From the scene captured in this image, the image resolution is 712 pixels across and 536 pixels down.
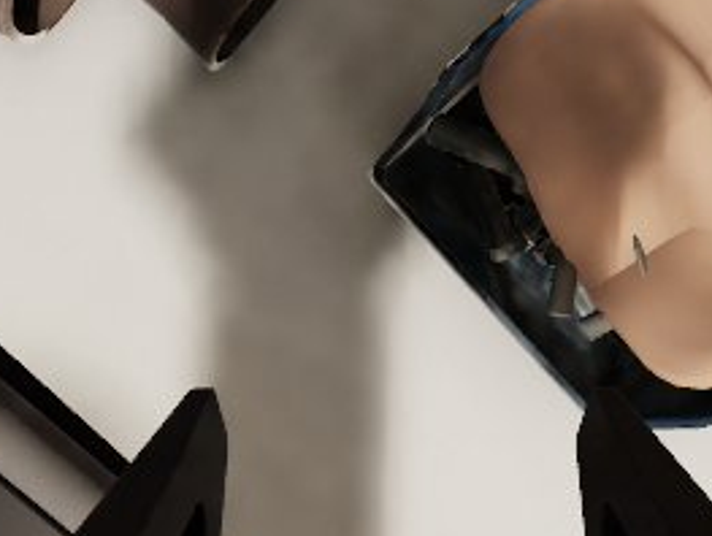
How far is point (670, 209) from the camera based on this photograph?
0.554ft

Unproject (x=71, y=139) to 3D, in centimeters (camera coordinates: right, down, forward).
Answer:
(-8.3, -3.7, 22.1)

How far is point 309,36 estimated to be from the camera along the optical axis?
0.224 meters

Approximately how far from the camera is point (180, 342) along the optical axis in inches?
8.82

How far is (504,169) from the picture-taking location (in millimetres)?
180

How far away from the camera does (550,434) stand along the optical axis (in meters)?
0.231

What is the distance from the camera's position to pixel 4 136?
22.0 cm

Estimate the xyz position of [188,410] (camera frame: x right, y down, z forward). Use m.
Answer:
(-0.021, 0.019, 0.094)

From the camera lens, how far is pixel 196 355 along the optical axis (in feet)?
0.736

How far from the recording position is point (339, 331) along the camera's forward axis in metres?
0.227

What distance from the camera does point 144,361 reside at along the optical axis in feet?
0.734
